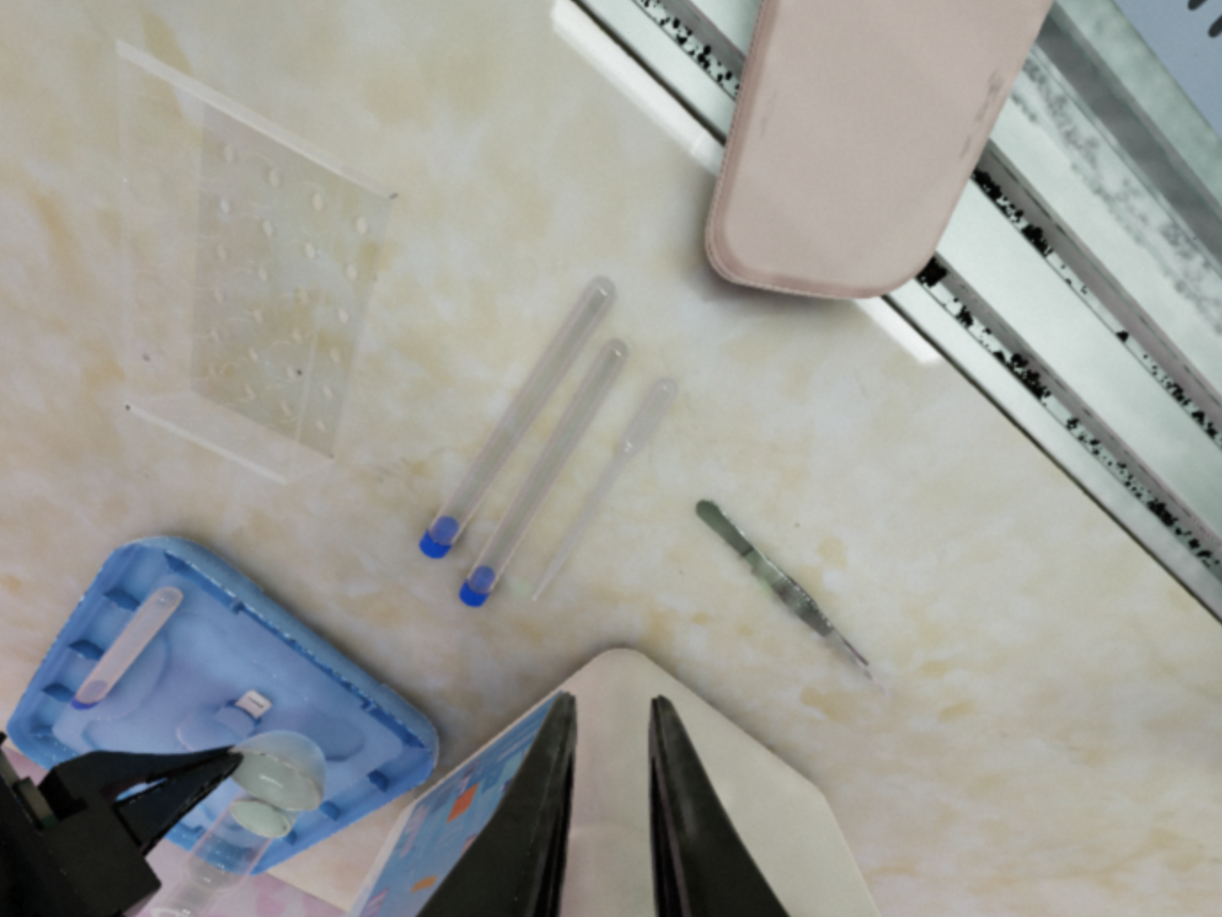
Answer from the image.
I want the one farther from the camera, the test tube at (565, 446) or the white porcelain dish at (281, 757).
Answer: the white porcelain dish
Give me the depth of the plastic dropper at (640, 436).
Answer: 17.8 cm
At what distance from the camera does the clear plastic rack at (237, 155) appear?
Answer: 13.6 cm
What's the physical length of the clear plastic rack at (237, 155)?
Answer: 13.2 cm
